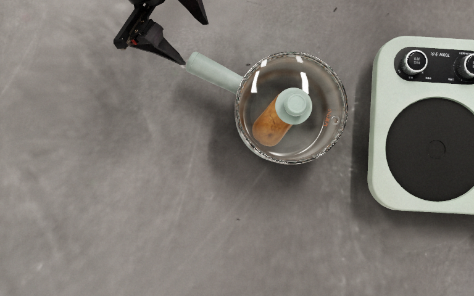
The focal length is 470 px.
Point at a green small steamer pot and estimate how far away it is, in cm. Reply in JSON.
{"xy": [205, 66], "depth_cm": 66.4}
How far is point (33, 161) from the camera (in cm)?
72.3
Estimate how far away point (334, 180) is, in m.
0.737
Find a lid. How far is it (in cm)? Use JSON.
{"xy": [300, 121], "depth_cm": 62.7}
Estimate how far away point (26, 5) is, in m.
0.732
